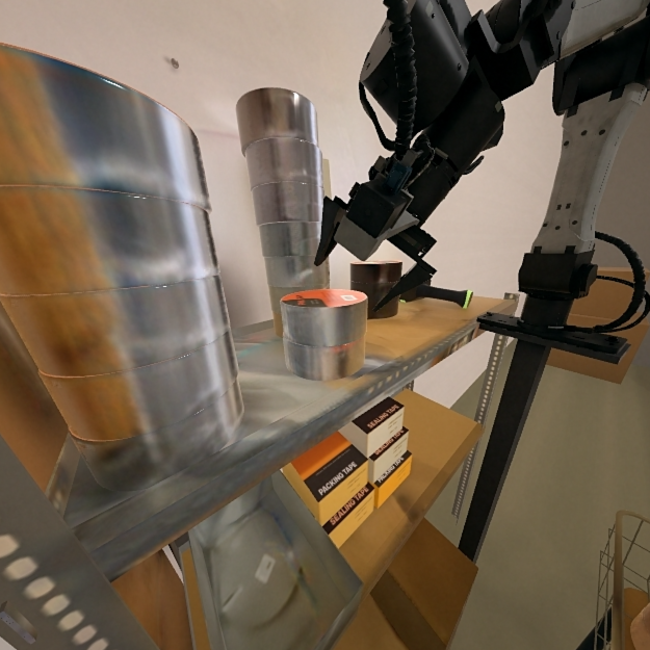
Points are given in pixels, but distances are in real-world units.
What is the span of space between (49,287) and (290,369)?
239 mm

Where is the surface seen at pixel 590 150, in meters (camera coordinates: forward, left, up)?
(0.295, -0.365, 0.238)

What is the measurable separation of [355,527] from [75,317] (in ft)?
2.23

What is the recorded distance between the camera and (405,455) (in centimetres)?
62.4

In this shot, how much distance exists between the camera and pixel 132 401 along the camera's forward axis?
144 mm

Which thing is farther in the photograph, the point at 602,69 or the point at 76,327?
the point at 602,69

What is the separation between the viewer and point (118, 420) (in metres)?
0.14

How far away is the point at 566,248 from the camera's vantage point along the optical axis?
0.33m

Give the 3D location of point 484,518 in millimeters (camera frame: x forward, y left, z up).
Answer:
(575, -434, -525)

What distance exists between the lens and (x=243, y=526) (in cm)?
54.3

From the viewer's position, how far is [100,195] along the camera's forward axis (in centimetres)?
11.4

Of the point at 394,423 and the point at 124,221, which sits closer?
the point at 124,221

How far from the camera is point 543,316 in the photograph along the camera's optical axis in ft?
1.27

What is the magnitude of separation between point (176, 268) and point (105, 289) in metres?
0.04

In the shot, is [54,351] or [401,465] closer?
[54,351]

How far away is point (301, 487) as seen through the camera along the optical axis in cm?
50.6

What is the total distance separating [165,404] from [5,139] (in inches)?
6.03
